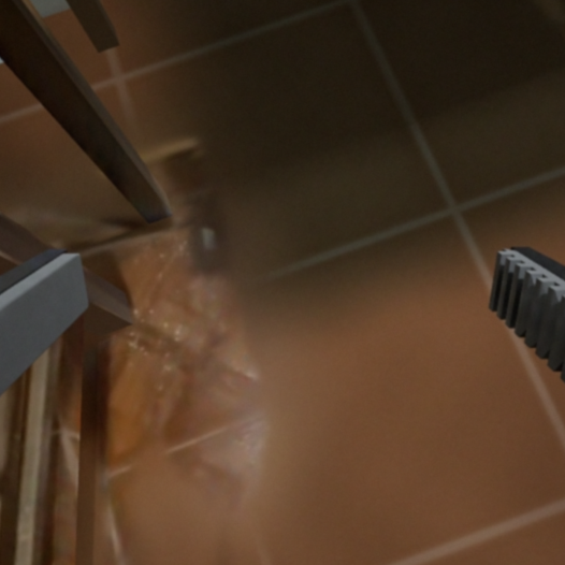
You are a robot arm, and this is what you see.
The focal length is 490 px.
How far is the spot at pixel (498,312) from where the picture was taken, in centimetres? 9.3 centimetres
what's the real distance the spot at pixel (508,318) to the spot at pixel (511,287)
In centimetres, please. 0.6 centimetres
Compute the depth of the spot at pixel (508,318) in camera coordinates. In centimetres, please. 8.9 centimetres
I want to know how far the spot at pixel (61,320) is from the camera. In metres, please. 0.088 metres
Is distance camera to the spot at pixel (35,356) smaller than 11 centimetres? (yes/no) Yes
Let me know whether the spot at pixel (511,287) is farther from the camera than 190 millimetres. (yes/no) No
